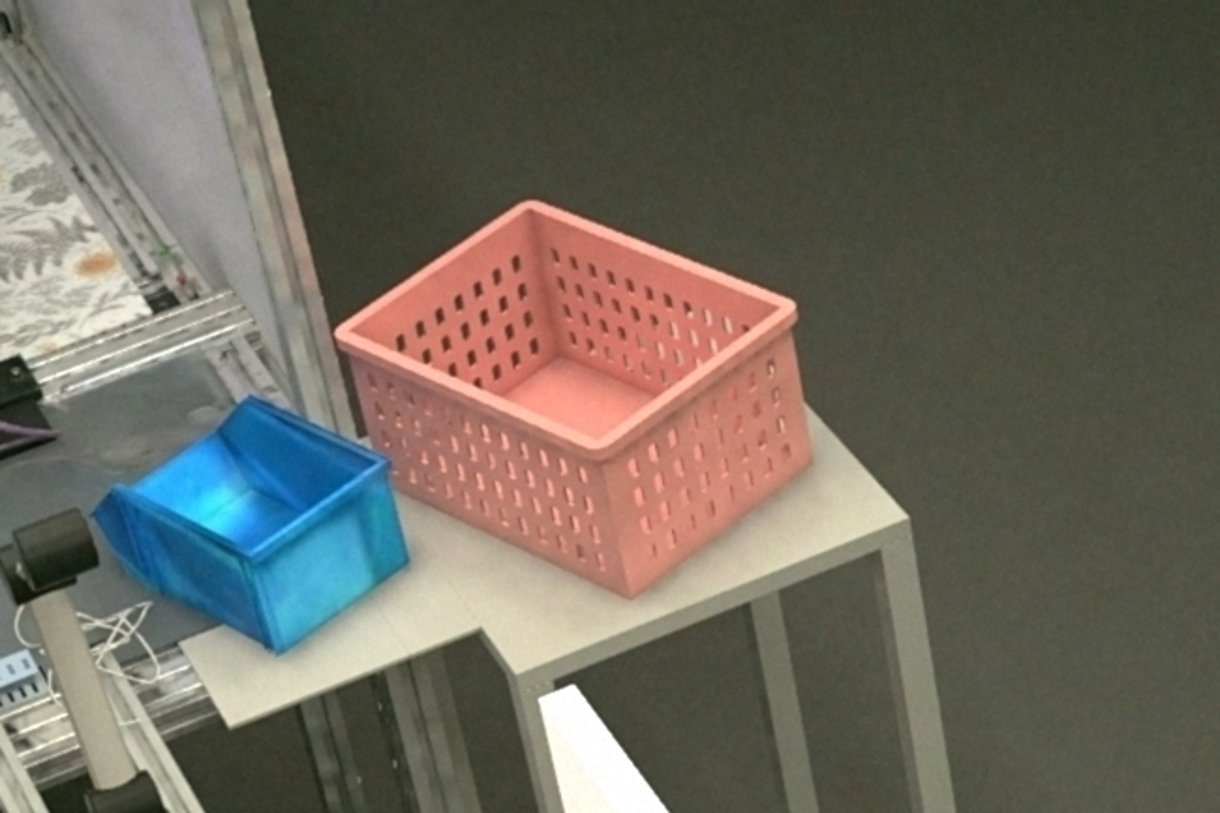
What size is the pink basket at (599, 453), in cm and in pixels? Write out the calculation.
True size ≈ 39.4 cm
Opposite edges: (382, 296), (786, 486)
Apparent size = sqrt((786 - 382)^2 + (486 - 296)^2) = 446 px
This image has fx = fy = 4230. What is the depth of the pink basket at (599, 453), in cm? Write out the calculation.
Depth = focal length * true size / apparent size = 4230 * 39.4 / 446 = 373.7 cm
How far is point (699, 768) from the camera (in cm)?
461.4
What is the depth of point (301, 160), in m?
5.797
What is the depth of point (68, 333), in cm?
410.1
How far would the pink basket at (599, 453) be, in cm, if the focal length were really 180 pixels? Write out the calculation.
Depth = focal length * true size / apparent size = 180 * 39.4 / 446 = 15.9 cm
